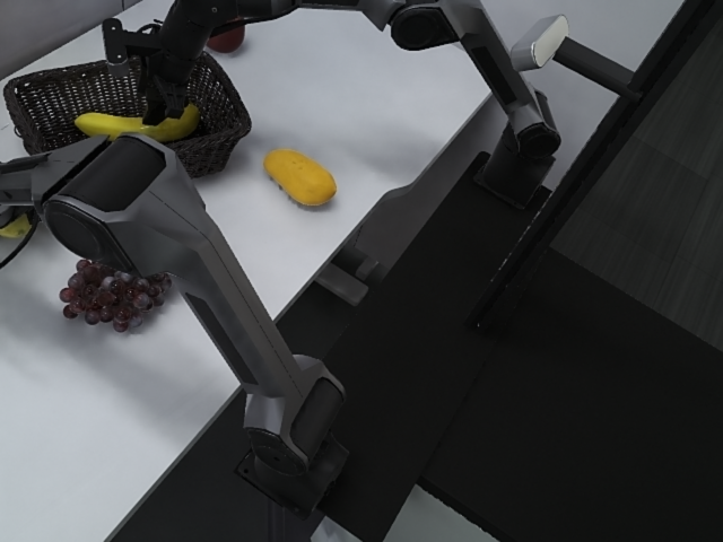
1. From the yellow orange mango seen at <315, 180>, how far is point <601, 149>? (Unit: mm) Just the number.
447
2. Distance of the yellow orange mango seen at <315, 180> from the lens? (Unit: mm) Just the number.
1012
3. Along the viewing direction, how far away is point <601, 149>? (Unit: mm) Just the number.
684
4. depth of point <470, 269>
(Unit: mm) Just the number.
1027
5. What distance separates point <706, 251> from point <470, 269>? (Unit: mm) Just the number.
1626
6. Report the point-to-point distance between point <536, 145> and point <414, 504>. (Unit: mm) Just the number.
535
